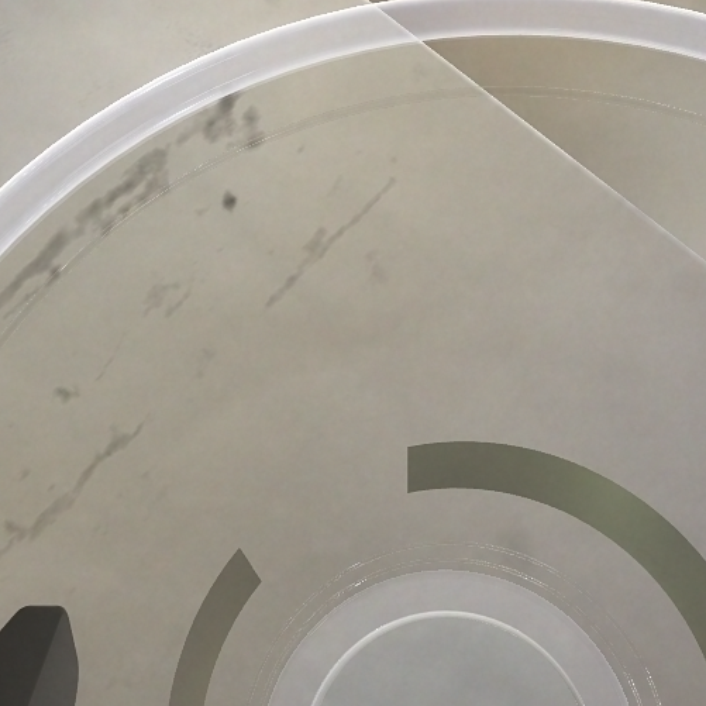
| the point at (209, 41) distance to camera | 0.25 meters |
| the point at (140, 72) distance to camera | 0.24 meters |
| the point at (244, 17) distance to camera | 0.25 meters |
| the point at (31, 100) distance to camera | 0.24 meters |
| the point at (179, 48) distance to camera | 0.25 meters |
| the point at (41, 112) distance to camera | 0.24 meters |
